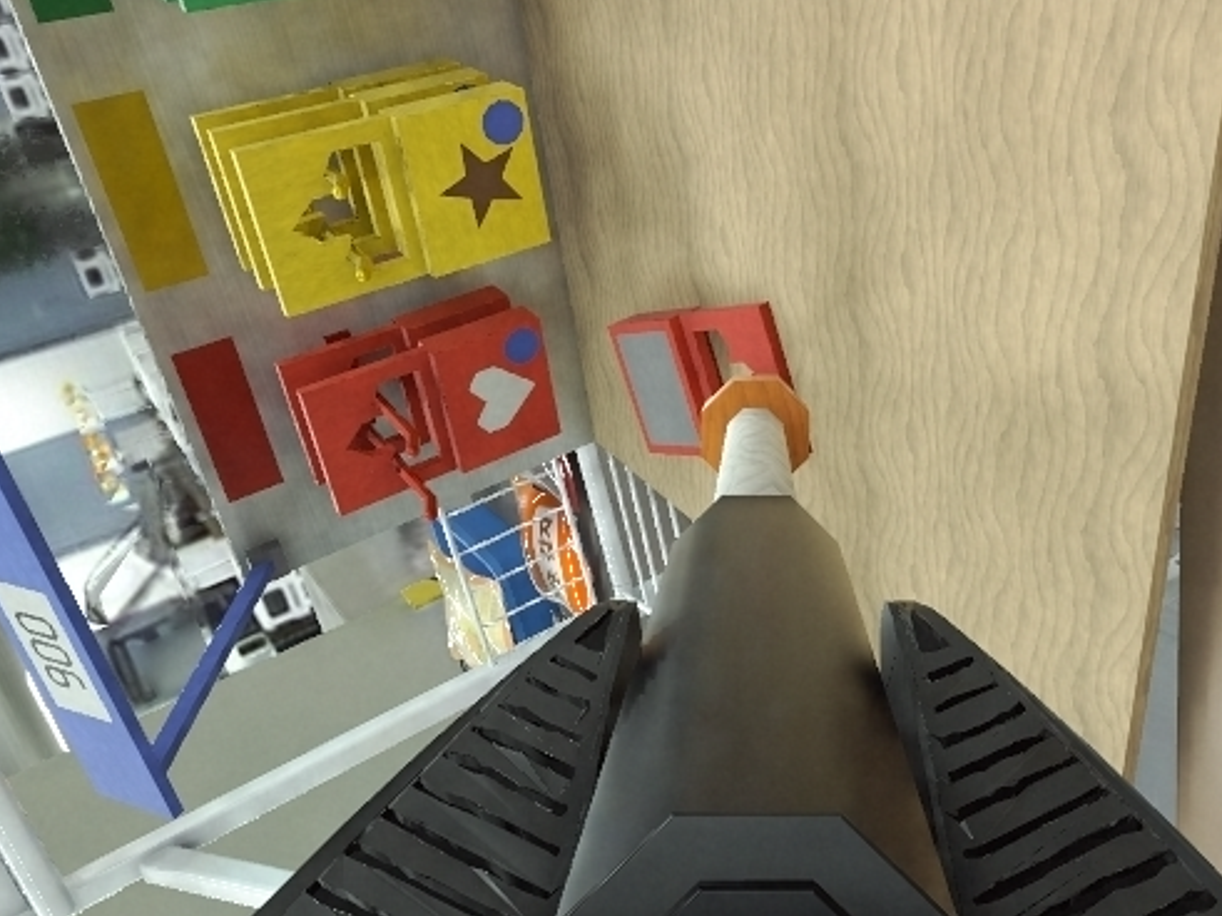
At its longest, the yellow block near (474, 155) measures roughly 10.9 centimetres.
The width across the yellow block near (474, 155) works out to 6.4 centimetres.
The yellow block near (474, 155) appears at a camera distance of 42.7 centimetres.
